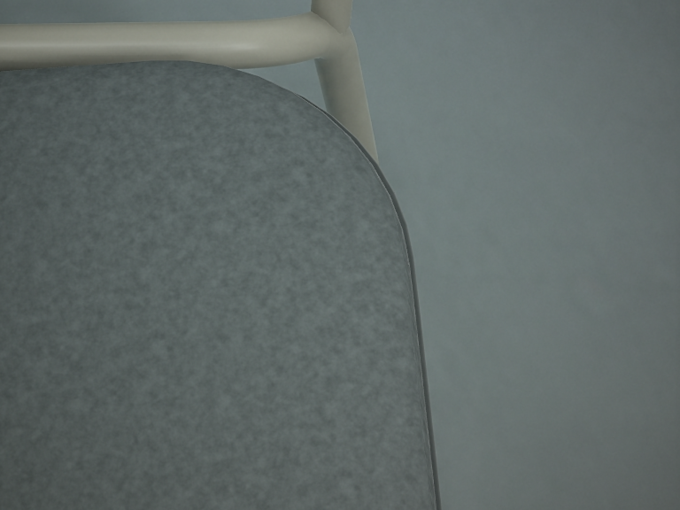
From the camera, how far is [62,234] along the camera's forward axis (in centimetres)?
94.0

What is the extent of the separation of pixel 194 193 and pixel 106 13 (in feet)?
1.793

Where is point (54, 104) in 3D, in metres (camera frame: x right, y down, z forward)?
(-0.136, -0.072, 0.963)

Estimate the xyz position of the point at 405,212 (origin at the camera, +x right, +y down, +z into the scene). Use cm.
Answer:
(4.6, -3.0, 143.5)

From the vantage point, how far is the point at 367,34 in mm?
1470

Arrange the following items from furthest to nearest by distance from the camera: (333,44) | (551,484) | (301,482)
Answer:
(551,484) > (333,44) > (301,482)

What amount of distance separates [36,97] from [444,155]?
1.743 feet

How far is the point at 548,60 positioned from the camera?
1471mm

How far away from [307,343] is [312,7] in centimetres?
21.8

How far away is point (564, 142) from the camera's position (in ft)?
4.774

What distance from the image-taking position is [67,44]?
1.008 m

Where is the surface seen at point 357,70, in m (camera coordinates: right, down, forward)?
(0.010, -0.103, 1.125)

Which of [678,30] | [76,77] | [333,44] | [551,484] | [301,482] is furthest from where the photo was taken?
[678,30]

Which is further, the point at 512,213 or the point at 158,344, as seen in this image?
the point at 512,213

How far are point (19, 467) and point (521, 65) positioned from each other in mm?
668

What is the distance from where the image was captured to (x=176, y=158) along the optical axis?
3.125 feet

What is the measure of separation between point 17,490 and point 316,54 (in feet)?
0.954

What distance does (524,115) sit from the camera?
145.9cm

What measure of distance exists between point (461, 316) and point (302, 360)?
0.503 metres

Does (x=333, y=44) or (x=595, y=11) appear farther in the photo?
(x=595, y=11)

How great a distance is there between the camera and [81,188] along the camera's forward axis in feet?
3.104

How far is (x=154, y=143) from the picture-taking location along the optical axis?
0.955 meters

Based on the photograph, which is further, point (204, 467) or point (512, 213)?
point (512, 213)
